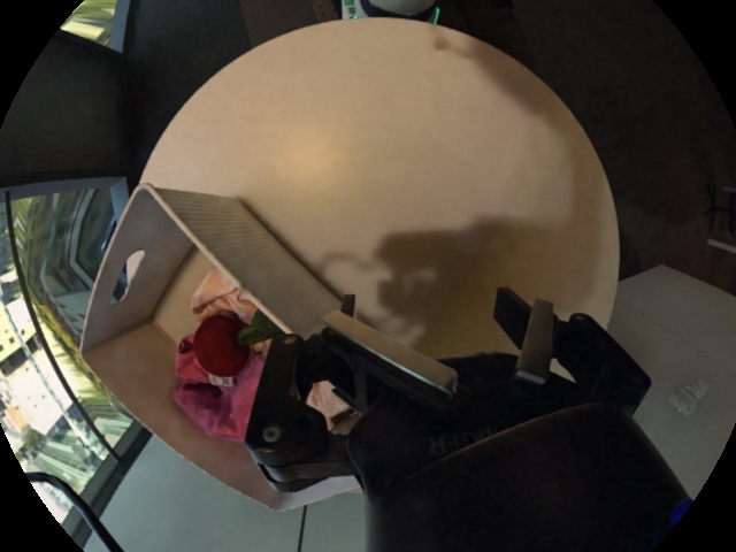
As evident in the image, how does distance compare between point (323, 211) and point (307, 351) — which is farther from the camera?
point (323, 211)

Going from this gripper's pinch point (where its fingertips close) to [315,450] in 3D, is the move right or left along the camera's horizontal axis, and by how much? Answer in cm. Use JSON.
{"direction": "left", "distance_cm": 5.1}

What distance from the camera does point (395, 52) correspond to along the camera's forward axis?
0.263 m

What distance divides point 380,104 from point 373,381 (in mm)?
313

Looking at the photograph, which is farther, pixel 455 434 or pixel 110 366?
pixel 110 366

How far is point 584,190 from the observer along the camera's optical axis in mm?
318

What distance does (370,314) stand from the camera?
14.49 inches

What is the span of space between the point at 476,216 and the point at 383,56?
0.792ft

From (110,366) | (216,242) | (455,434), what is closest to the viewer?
(455,434)

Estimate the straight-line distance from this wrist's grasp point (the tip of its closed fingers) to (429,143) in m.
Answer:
0.224

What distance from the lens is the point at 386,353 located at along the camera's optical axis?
0.083 m

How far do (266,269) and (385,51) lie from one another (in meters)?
0.303

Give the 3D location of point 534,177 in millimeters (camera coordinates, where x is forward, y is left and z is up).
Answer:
(314, -231, 137)

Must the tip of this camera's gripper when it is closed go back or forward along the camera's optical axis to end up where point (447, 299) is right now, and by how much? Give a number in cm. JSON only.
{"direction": "forward", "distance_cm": 19.5}

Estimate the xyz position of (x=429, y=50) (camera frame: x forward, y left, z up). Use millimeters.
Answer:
(261, -79, 292)

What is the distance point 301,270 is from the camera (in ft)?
1.068

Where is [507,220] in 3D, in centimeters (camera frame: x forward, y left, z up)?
(33.2, -19.0, 7.6)

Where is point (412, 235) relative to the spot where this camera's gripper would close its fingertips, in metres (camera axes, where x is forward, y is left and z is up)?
(0.167, -0.019, 0.064)

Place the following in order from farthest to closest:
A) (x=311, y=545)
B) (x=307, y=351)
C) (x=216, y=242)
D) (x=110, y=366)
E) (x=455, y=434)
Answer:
(x=311, y=545) → (x=110, y=366) → (x=216, y=242) → (x=307, y=351) → (x=455, y=434)

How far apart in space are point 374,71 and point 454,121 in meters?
0.119

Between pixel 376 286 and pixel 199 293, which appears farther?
pixel 376 286

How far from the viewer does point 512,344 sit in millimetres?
392

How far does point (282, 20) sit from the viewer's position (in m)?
0.389

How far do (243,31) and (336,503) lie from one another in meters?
2.328

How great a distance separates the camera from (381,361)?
85 mm

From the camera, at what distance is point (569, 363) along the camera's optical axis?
10.6 centimetres
